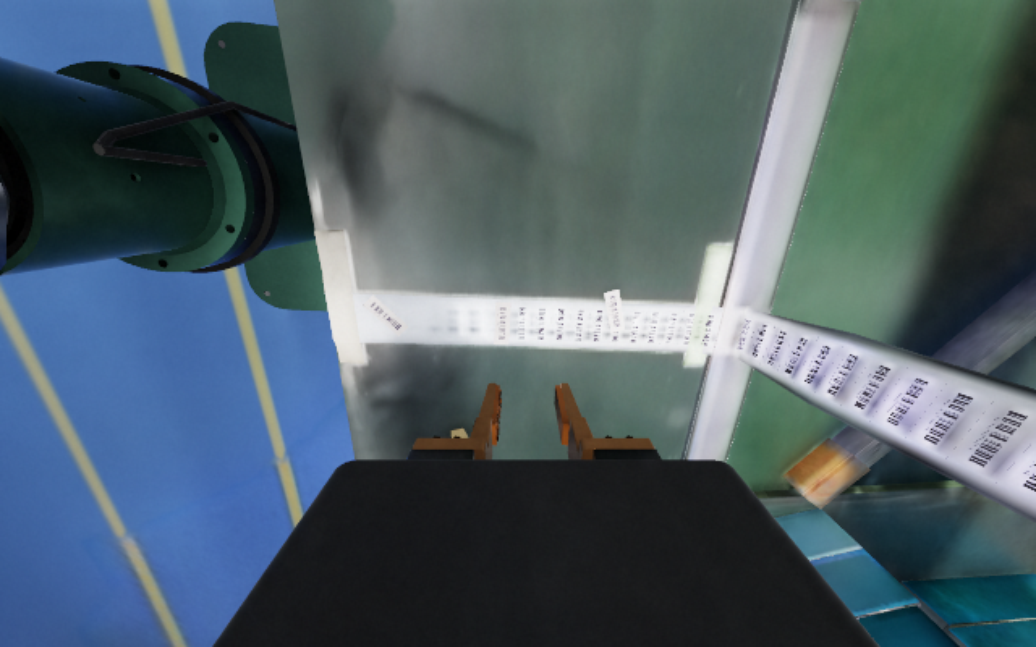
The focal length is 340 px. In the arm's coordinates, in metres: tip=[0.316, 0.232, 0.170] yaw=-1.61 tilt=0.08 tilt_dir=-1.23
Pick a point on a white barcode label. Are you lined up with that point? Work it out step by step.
White barcode label: pixel (386, 314)
Going straight down, the gripper lands at: (518, 342)
Error right in the image ≈ -0.096 m
Error up in the image ≈ 0.025 m
Image right, in the arm's axes = (cos(yaw), sin(yaw)) = (cos(-1.61), sin(-1.61)) = (-0.039, -0.999)
Image up, in the arm's axes = (-sin(yaw), cos(yaw)) = (0.999, -0.039)
Move = error right * image right + error up * image up = -0.096 * (-0.039, -0.999) + 0.025 * (0.999, -0.039) = (0.029, 0.095) m
New position = tip + move = (0.316, 0.232) + (0.029, 0.095) = (0.345, 0.327) m
Length of the move = sqrt(0.029^2 + 0.095^2) = 0.099 m
Lined up (within 0.02 m)? 0.099 >= 0.02, so no
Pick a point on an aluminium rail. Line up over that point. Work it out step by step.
Aluminium rail: pixel (766, 248)
Going straight down, the gripper lands at: (518, 342)
Error right in the image ≈ 0.177 m
Error up in the image ≈ 0.071 m
Image right, in the arm's axes = (cos(yaw), sin(yaw)) = (cos(-1.61), sin(-1.61)) = (-0.039, -0.999)
Image up, in the arm's axes = (-sin(yaw), cos(yaw)) = (0.999, -0.039)
Move = error right * image right + error up * image up = 0.177 * (-0.039, -0.999) + 0.071 * (0.999, -0.039) = (0.064, -0.180) m
New position = tip + move = (0.316, 0.232) + (0.064, -0.180) = (0.380, 0.052) m
Length of the move = sqrt(0.064^2 + (-0.180)^2) = 0.191 m
Lined up to begin with (within 0.02 m)? 0.191 >= 0.02, so no
